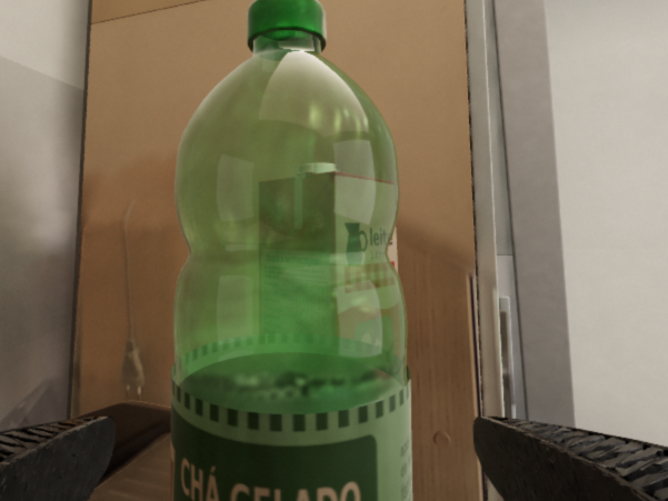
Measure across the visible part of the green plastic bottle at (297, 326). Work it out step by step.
Actual span ≈ 7.1 cm
Edges: (173, 326), (406, 326)
Span in pixels = 406 - 173 = 233 px
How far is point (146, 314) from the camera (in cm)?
44.8
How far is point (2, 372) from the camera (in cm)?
45.7
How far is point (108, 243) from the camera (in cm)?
47.3
